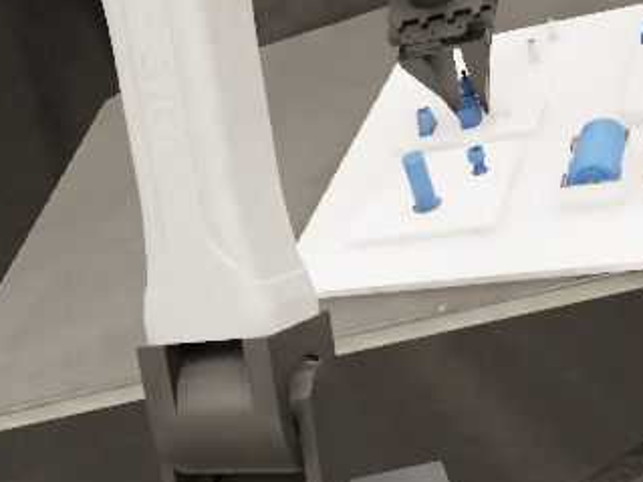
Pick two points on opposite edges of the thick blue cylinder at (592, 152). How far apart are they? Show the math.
Actual span ≈ 3.3 cm
Opposite edges: (574, 147), (622, 161)
Span in pixels = √((622 − 574)² + (161 − 147)²) = 50 px
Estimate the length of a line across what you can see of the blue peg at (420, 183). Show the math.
Actual span ≈ 4.3 cm
Opposite edges: (411, 153), (429, 209)
Span in pixels = √((429 − 411)² + (209 − 153)²) = 59 px
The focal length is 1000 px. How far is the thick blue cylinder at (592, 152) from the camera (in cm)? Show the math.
Depth = focal length × actual span ÷ span in pixels = 1000 × 3.3 ÷ 50 = 66.0 cm
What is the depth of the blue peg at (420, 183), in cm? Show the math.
Depth = focal length × actual span ÷ span in pixels = 1000 × 4.3 ÷ 59 = 72.9 cm
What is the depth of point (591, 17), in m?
0.892
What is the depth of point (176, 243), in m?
0.421
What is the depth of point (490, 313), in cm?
65.1
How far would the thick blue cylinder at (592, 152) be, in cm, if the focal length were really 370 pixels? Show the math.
Depth = focal length × actual span ÷ span in pixels = 370 × 3.3 ÷ 50 = 24.4 cm
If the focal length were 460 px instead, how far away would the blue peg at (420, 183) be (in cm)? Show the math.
Depth = focal length × actual span ÷ span in pixels = 460 × 4.3 ÷ 59 = 33.5 cm
